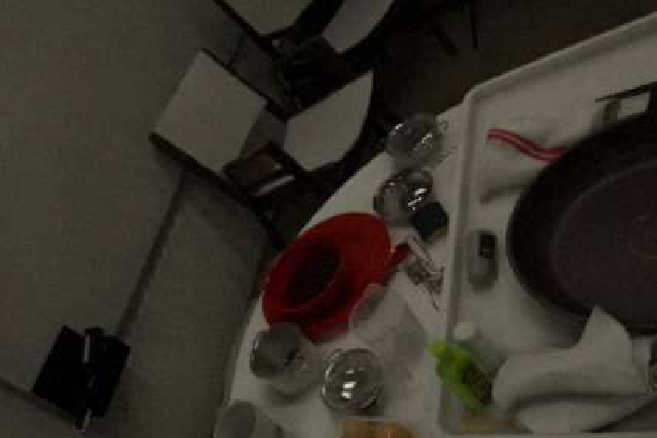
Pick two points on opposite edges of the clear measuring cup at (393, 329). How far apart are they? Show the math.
Actual size ≈ 7.3 cm
Endpoints: (372, 348), (413, 313)
Apparent size = √((413 - 372)² + (348 - 313)²) = 54 px
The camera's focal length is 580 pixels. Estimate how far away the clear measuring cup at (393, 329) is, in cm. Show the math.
Depth = focal length · actual size / apparent size = 580 · 7.3 / 54 = 78.4 cm
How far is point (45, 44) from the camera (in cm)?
172.4
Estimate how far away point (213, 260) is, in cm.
213.0
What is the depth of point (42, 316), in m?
1.537
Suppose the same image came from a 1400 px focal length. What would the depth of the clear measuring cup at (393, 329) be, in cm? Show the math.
Depth = focal length · actual size / apparent size = 1400 · 7.3 / 54 = 189.3 cm
